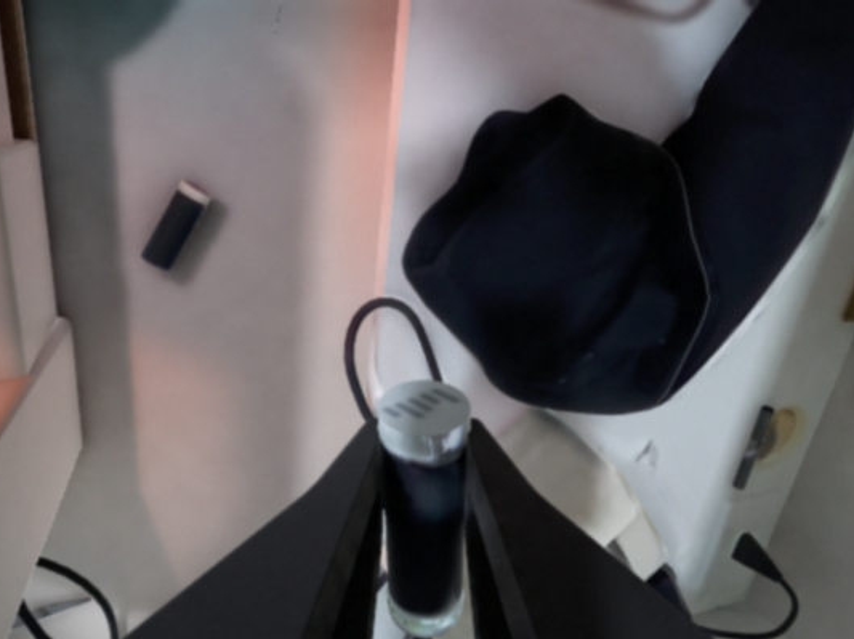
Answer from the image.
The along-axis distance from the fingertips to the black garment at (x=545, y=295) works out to 0.180 m.
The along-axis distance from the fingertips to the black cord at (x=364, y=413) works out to 0.159 m.
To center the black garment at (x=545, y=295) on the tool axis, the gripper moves 0.067 m to the right and 0.056 m down.
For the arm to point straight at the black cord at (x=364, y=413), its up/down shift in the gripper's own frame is 0.126 m down.
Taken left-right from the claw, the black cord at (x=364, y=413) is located 0.030 m to the left.
